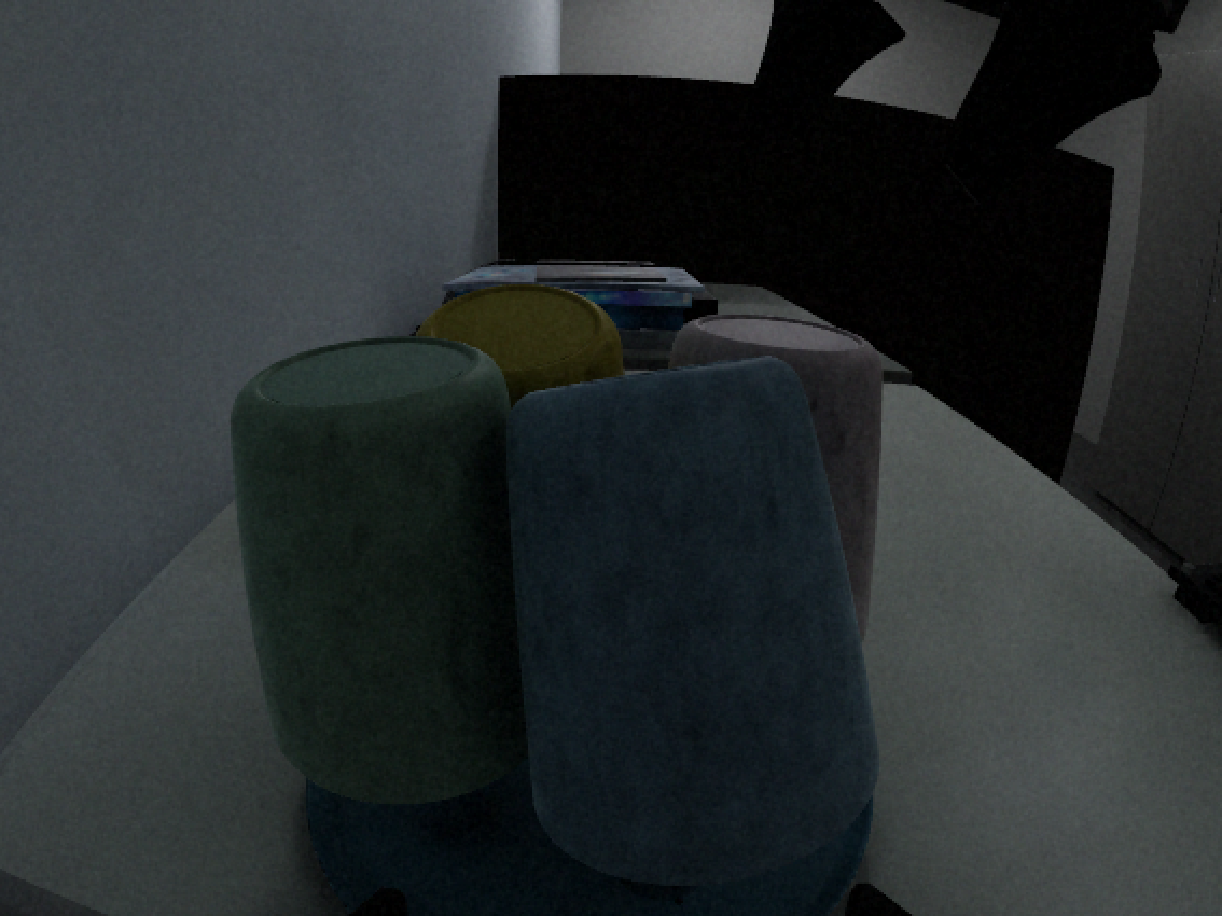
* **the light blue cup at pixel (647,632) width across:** 5.9 centimeters.
